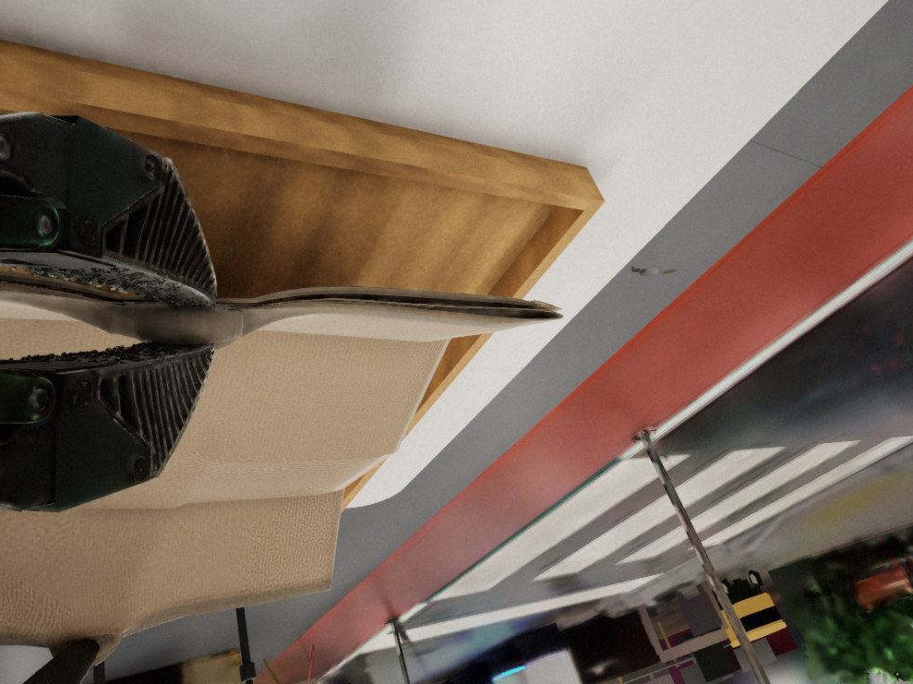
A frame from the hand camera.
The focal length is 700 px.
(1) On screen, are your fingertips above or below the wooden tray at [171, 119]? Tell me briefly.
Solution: The fingertips appear below the wooden tray at [171, 119] in the image.
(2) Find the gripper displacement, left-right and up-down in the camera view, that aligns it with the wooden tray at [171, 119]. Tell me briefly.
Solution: Correction is 2.8cm left and 7.2cm up.
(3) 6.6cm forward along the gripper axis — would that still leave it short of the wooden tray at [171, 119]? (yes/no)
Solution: No.
